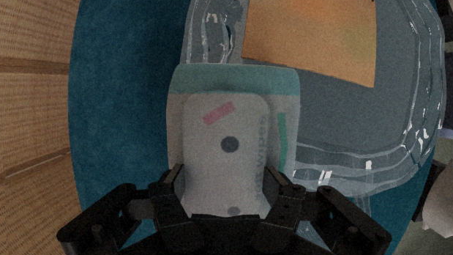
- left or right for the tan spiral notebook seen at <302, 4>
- right
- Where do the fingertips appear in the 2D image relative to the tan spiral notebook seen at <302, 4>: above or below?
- below
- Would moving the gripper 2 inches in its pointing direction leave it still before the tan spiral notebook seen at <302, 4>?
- yes
